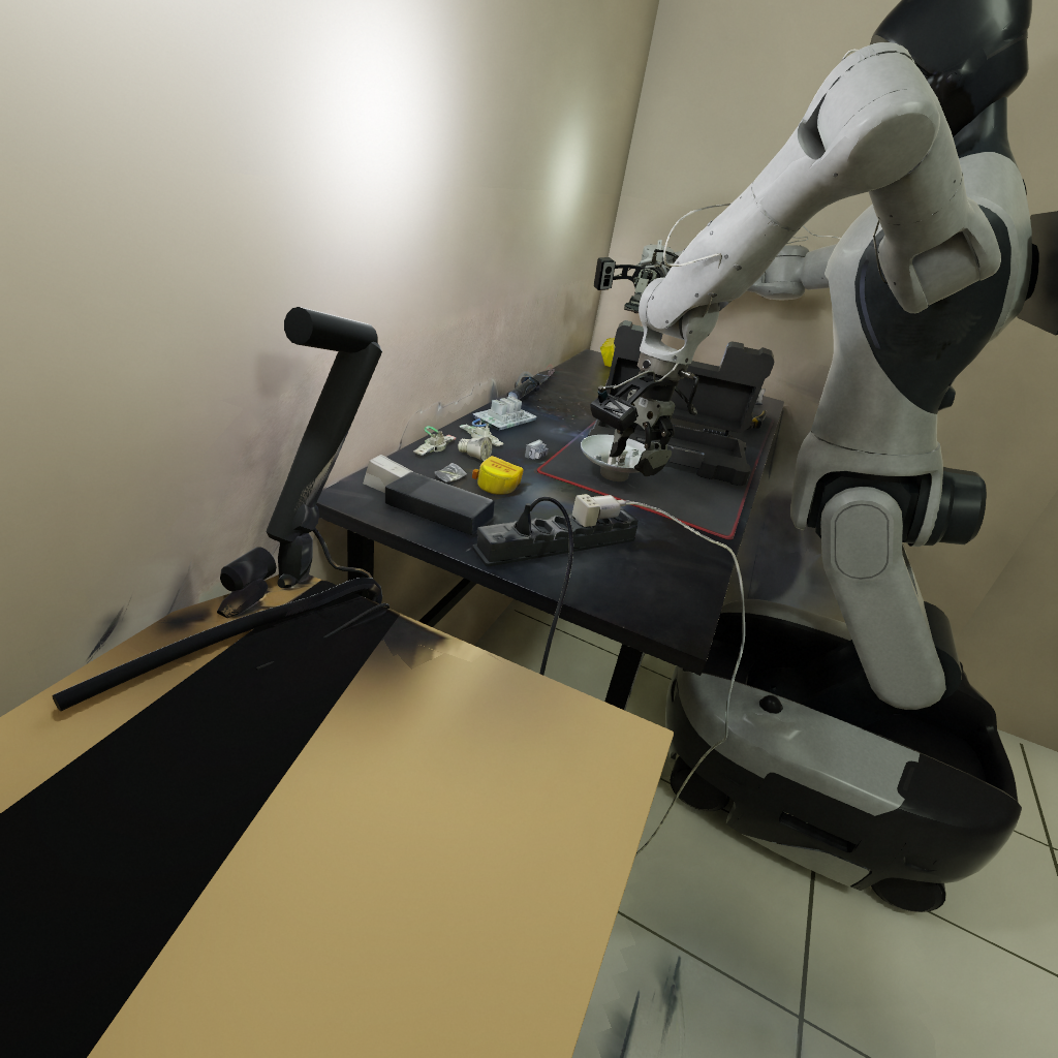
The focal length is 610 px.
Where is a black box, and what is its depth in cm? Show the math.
Location: (449, 503)
Edges: (388, 484), (489, 520)
Apparent size = sqrt((489 - 388)**2 + (520 - 484)**2) = 107 px
Real size ~ 16.1 cm
Depth = focal length * real size / apparent size = 610 * 16.1 / 107 = 91.8 cm
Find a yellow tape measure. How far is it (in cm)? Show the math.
Location: (500, 471)
Edges: (477, 469), (518, 485)
Apparent size = sqrt((518 - 477)**2 + (485 - 469)**2) = 44 px
Real size ~ 7.4 cm
Depth = focal length * real size / apparent size = 610 * 7.4 / 44 = 102.6 cm
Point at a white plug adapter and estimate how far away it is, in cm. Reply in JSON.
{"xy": [604, 507], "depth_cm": 87.8}
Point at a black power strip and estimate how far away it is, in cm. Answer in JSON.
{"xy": [548, 537], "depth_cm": 85.2}
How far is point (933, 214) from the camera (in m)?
0.73
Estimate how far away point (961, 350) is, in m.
1.00
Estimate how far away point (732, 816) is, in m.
1.38
